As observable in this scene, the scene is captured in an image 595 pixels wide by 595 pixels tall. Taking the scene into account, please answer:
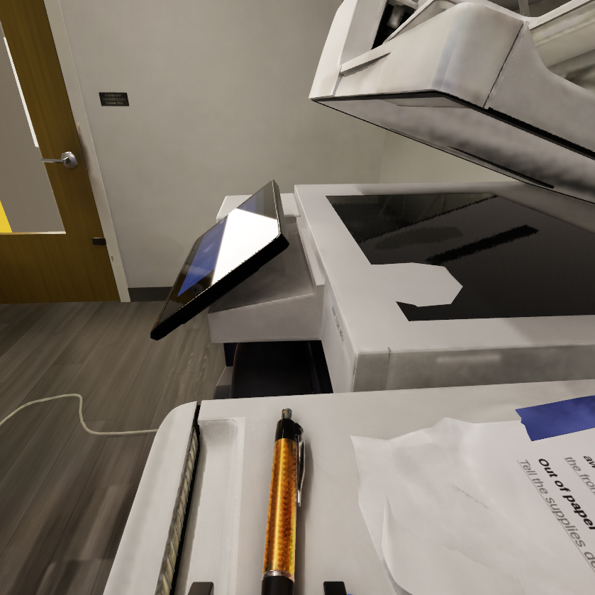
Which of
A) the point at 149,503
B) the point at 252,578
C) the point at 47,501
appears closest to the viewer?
the point at 252,578

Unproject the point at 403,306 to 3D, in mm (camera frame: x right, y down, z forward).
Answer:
(88, 8, 300)

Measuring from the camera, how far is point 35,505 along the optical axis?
1.156 meters

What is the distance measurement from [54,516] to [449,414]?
4.647 ft

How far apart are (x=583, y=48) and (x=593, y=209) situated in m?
0.361

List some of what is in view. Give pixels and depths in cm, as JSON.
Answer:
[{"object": "document feeder", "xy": [548, 132], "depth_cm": 18.9}]

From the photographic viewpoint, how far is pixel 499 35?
0.169 m

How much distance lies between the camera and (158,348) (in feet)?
6.394

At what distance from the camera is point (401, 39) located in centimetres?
23.6

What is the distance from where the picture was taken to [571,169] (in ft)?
0.955

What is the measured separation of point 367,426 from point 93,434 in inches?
61.48

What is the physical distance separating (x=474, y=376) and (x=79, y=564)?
1.282 metres

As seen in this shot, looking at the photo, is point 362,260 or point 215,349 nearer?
point 362,260

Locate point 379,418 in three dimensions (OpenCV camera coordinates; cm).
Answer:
(4.9, 7.2, 21.3)

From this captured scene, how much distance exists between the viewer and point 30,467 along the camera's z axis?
1.282 meters

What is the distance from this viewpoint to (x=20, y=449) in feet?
4.425

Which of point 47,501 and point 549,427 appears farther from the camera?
point 47,501

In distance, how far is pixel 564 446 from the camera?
19.6 centimetres
